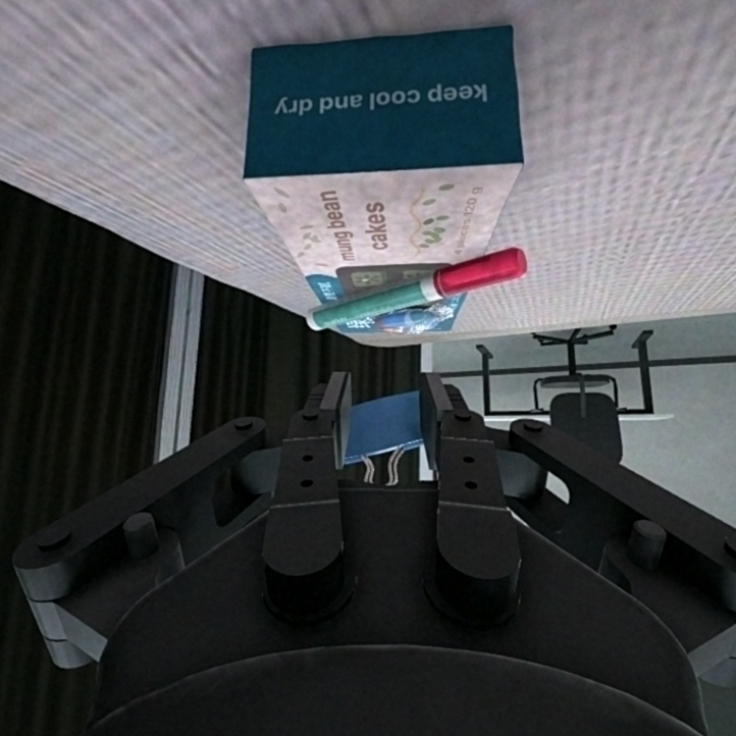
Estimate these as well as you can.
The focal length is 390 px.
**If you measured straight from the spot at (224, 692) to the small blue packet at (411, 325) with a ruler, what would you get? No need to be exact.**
10 inches

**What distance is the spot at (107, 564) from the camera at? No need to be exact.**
3 inches

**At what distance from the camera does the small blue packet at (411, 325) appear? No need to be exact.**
11 inches

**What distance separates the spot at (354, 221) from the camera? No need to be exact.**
6 inches

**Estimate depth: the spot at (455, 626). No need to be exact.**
2 inches

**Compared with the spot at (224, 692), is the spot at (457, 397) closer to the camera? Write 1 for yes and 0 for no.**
0

